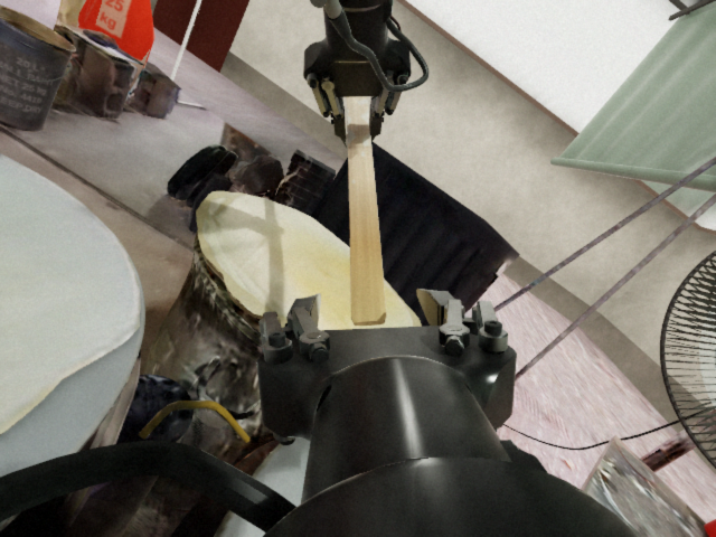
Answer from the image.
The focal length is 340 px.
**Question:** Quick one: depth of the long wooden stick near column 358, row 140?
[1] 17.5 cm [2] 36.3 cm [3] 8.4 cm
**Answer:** 2

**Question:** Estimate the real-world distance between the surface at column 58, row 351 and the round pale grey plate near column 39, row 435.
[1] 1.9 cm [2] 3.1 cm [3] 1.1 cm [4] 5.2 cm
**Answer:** 4

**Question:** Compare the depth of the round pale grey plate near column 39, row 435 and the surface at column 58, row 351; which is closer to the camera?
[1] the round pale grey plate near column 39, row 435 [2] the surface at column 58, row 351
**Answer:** 1

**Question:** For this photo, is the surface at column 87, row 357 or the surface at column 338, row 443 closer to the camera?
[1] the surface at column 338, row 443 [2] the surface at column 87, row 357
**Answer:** 1

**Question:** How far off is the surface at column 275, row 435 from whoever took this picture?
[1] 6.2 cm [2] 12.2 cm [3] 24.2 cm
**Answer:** 2

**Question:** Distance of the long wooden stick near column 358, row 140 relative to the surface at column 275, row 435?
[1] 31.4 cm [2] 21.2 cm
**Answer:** 1

